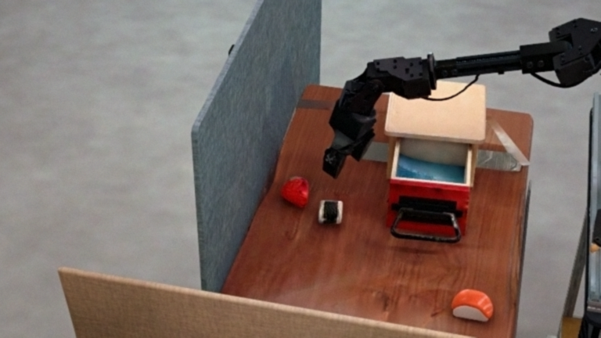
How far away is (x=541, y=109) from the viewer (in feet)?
10.18

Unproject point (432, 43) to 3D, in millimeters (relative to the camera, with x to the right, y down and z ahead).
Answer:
(410, -391, 3378)

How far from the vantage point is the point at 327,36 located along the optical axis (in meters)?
3.40

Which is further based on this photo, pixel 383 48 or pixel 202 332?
pixel 383 48

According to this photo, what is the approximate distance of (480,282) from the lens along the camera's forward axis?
5.147ft

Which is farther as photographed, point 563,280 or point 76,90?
point 76,90

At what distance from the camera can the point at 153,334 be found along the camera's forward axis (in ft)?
4.68

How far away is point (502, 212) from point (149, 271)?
1.12 meters

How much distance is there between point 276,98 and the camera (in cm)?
173.2

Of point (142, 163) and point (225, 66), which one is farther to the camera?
point (142, 163)

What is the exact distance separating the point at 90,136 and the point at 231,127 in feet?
5.24

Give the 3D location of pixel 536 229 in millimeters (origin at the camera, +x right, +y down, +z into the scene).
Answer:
(586, 151, 2699)

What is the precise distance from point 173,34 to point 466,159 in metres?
1.86

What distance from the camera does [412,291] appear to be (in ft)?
5.10

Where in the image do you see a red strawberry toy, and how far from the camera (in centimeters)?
[296,195], 168.1 centimeters

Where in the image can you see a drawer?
(422,213)

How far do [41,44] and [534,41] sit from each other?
60.26 inches

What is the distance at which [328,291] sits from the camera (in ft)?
5.09

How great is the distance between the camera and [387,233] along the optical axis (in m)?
1.65
